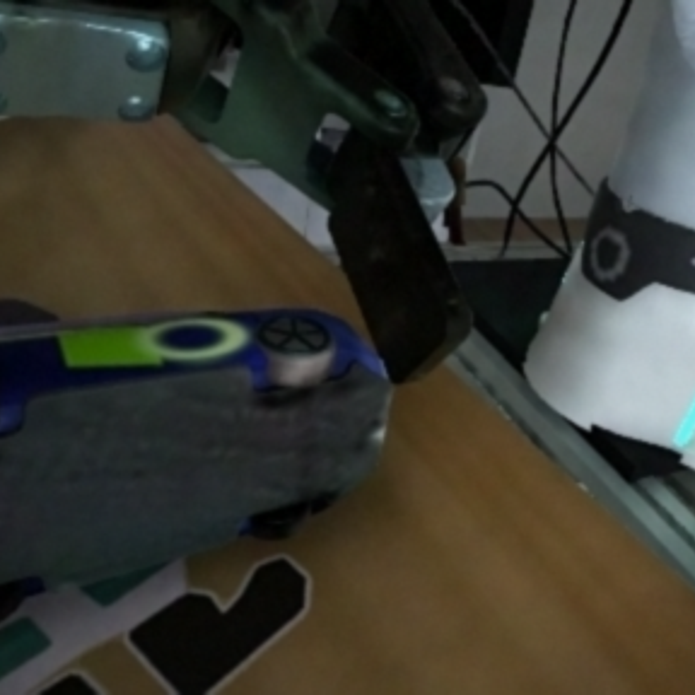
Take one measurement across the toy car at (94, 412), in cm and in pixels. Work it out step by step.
Actual size ≈ 3.3 cm
Edges: (85, 318), (110, 578)
Size in pixels = √((110 − 85)² + (578 − 318)²) = 261 px
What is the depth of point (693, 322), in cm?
40.5
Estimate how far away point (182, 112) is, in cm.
13.7
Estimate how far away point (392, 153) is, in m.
0.122
